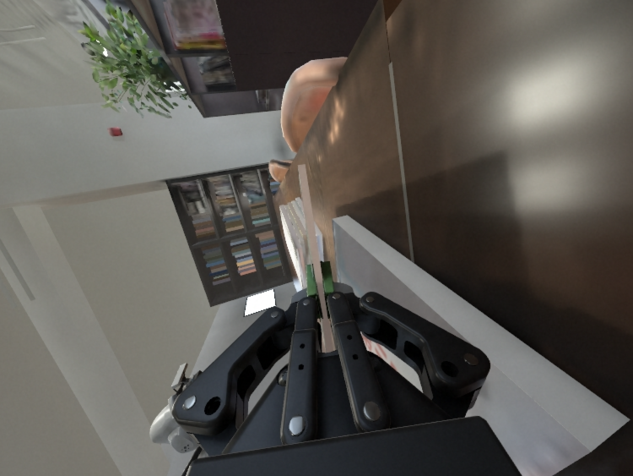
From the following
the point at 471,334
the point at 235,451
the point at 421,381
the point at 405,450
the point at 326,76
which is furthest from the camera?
the point at 326,76

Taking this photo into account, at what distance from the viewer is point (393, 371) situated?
0.081 m

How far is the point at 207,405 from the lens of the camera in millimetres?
77

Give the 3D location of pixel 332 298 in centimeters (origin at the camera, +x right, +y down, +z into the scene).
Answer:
(1.0, 3.7, 11.6)

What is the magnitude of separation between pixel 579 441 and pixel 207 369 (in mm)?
168

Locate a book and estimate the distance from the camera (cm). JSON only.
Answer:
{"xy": [291, 232], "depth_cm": 58.6}

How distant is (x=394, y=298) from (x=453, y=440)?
0.618 feet

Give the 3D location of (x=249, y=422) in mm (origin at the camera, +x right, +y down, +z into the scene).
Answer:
(-24, 68, 72)

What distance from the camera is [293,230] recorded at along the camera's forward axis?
1.941 ft

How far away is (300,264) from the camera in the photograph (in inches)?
22.56

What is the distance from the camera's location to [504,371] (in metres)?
0.111

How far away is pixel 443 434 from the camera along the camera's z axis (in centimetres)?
3.0

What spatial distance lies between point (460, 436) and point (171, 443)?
105.2 cm

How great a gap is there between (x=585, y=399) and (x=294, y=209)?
0.617 m

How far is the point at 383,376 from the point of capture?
0.079 meters

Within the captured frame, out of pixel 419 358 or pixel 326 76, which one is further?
pixel 326 76

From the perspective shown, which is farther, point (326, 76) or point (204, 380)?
point (326, 76)

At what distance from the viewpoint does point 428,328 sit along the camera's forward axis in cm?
9.1
